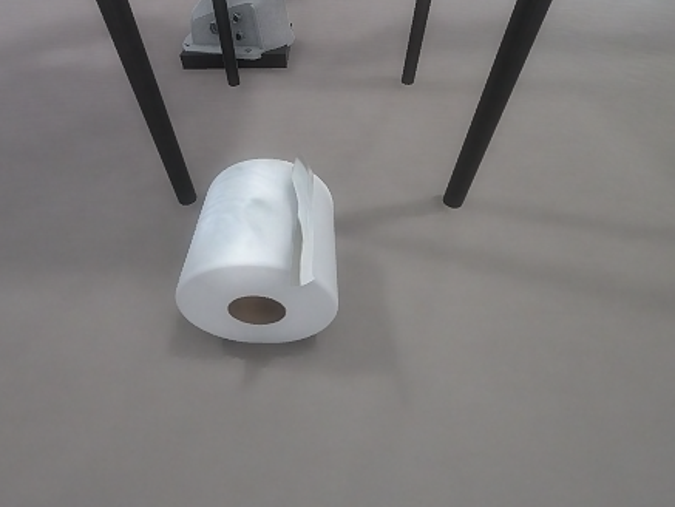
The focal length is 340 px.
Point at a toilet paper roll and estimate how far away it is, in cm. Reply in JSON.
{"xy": [275, 252], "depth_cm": 20.7}
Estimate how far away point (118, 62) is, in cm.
69.9
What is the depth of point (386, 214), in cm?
37.7
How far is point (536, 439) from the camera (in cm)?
22.8
